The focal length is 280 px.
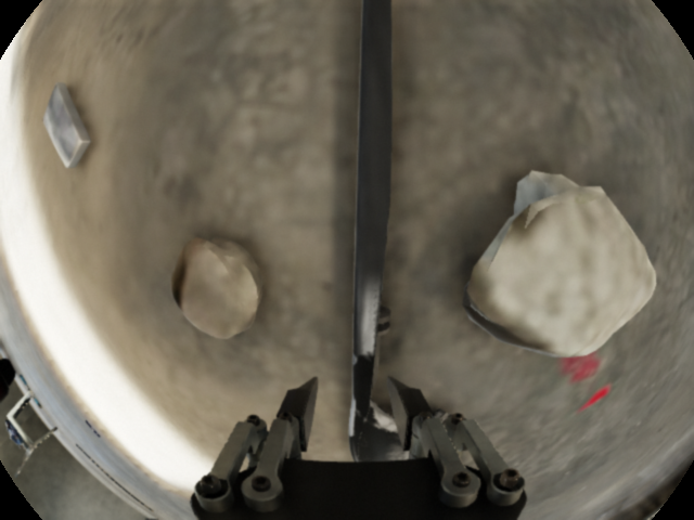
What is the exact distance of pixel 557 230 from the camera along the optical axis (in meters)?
0.104

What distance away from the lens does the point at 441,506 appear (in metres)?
0.049

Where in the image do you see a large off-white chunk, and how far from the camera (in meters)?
(574, 248), 0.104 meters

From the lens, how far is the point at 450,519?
44 millimetres

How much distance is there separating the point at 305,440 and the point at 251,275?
0.100 meters

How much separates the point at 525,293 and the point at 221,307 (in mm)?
175

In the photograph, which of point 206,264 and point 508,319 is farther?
point 206,264

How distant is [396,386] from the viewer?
0.136 metres

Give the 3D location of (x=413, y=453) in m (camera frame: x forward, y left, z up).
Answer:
(0.093, -0.028, -0.080)

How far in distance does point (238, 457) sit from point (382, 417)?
0.146m

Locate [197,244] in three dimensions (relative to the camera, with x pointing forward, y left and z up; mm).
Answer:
(158, 95, 10)

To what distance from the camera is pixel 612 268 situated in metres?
0.100

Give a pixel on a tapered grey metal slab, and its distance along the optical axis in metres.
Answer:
(68,145), 0.163 metres

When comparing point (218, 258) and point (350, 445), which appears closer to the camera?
point (218, 258)

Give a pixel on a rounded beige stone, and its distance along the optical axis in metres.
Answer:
[210, 299], 0.160 metres

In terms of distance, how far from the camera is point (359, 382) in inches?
6.98

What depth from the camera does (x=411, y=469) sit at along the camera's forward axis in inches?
2.62

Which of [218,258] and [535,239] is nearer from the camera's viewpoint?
[535,239]

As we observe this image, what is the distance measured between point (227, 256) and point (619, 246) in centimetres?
22.8

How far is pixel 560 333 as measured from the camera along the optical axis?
0.125 meters
